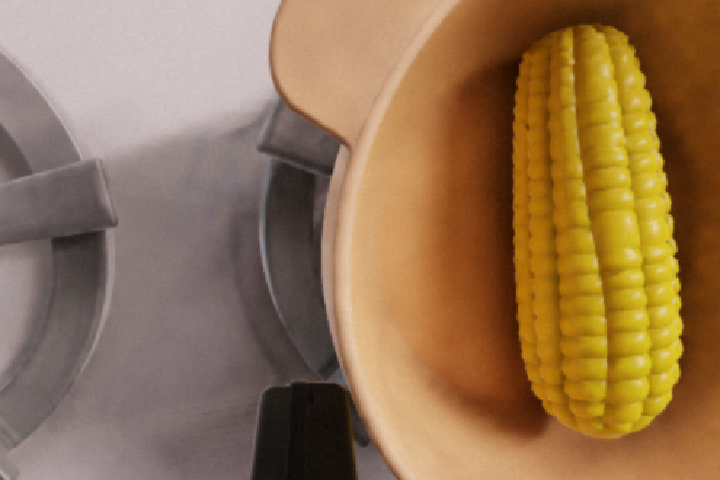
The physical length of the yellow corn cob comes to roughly 8.4 cm.
